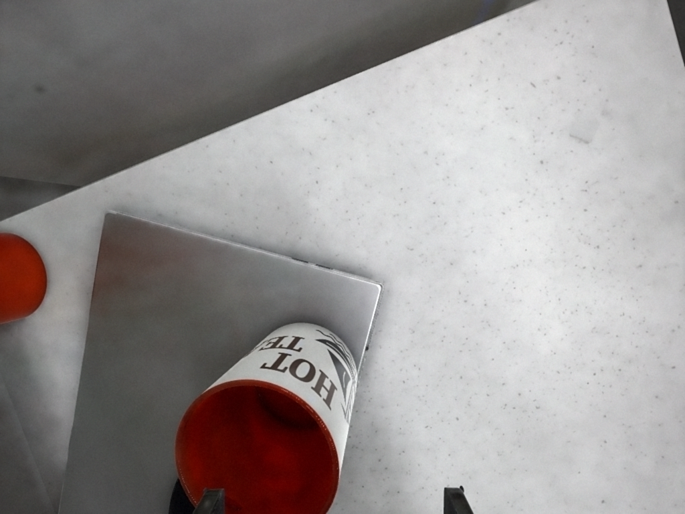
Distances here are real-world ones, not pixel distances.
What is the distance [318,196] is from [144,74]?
0.178m

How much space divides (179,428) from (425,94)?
0.261 m

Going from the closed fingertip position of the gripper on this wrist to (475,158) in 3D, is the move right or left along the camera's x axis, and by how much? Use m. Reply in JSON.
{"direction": "right", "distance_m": 0.101}

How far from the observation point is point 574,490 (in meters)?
0.252

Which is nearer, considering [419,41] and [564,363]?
[564,363]

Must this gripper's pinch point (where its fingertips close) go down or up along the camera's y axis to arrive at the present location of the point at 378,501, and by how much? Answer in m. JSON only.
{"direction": "down", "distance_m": 0.109}

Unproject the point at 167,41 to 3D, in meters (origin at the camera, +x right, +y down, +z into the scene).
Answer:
(-0.131, -0.161, 0.242)

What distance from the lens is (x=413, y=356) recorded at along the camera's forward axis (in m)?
0.259

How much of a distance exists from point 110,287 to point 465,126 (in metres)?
0.307

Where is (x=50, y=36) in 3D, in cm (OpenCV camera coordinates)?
(-18.6, -14.0, 20.6)

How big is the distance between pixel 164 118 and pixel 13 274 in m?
0.196

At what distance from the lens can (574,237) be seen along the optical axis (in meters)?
0.235

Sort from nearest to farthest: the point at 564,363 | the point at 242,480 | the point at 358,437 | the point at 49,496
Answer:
the point at 242,480 → the point at 564,363 → the point at 358,437 → the point at 49,496

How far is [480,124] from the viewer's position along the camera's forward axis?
0.236m

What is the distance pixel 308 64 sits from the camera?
1.094 ft

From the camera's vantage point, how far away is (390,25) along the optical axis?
317mm

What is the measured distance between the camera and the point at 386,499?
0.273 meters

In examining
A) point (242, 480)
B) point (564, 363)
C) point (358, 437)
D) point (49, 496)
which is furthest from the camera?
point (49, 496)

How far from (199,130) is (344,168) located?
0.240m

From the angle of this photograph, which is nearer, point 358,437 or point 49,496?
point 358,437

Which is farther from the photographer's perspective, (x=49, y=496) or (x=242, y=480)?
(x=49, y=496)

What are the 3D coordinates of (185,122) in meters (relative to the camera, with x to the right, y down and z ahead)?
(-0.176, -0.151, 0.363)

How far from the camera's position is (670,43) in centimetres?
21.6

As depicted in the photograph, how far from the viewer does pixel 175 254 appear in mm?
255

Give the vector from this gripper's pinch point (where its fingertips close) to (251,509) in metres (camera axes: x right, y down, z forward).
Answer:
(-0.045, 0.036, 0.034)

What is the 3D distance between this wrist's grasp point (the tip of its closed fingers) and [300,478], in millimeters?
66

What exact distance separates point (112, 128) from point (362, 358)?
33.4 cm
